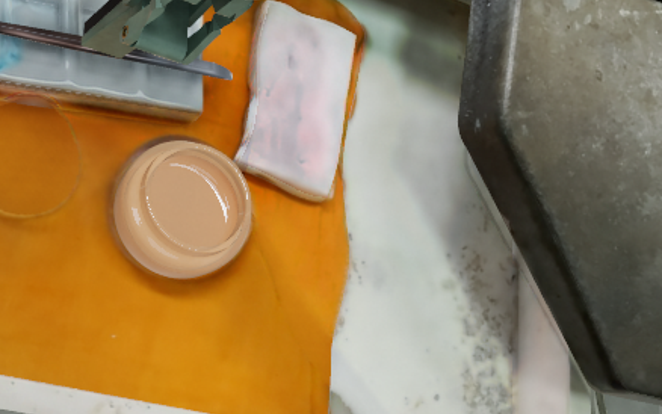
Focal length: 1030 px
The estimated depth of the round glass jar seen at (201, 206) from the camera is 581mm.
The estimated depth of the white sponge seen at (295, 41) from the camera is 646mm.
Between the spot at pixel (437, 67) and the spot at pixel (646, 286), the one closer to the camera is the spot at pixel (646, 286).
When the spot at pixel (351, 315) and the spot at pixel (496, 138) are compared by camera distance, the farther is the spot at pixel (351, 315).
